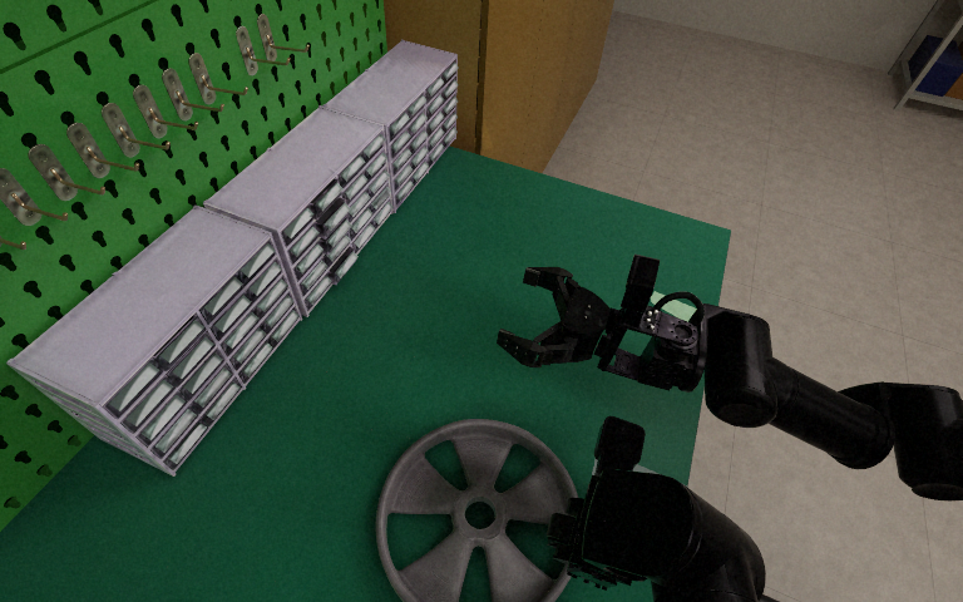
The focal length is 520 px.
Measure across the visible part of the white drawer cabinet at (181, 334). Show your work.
True size ≈ 25.6 cm
Endpoints: (111, 276), (245, 386)
Apparent size = sqrt((245 - 111)^2 + (386 - 276)^2) = 173 px
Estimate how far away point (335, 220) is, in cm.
91.7
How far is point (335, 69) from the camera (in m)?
1.06
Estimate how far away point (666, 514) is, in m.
0.39
